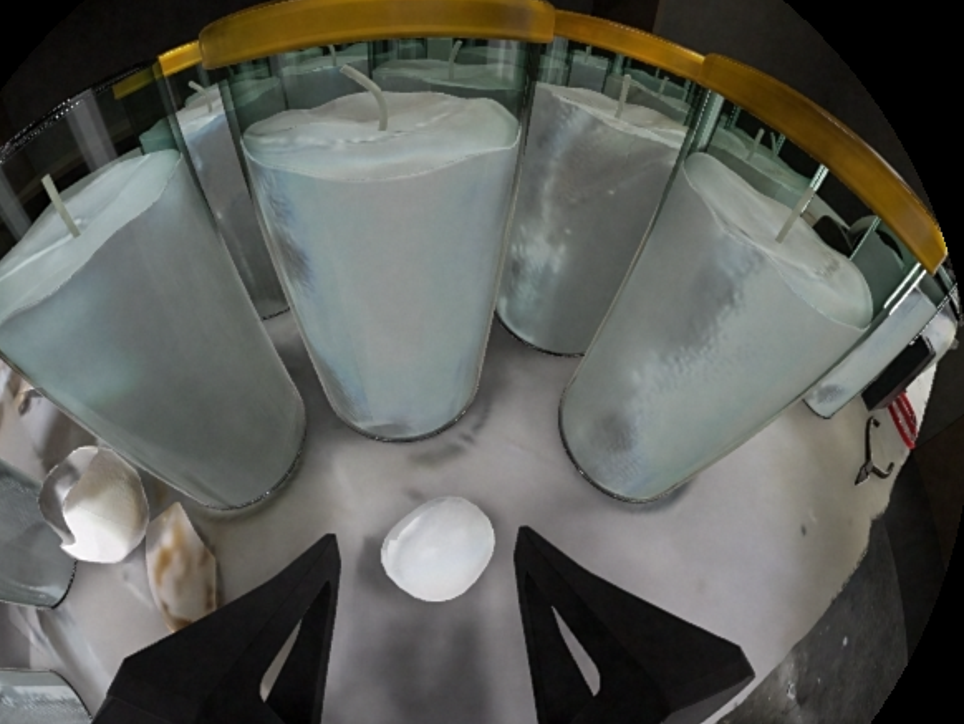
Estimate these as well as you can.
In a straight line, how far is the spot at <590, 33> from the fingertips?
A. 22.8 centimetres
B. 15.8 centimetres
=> B. 15.8 centimetres
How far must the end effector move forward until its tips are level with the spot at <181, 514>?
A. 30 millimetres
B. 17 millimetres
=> B. 17 millimetres
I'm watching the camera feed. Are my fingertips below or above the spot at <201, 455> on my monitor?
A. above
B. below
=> B. below
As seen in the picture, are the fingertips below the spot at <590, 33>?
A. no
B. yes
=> B. yes
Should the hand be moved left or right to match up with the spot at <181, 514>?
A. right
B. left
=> B. left
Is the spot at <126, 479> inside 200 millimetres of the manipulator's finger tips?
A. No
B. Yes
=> B. Yes
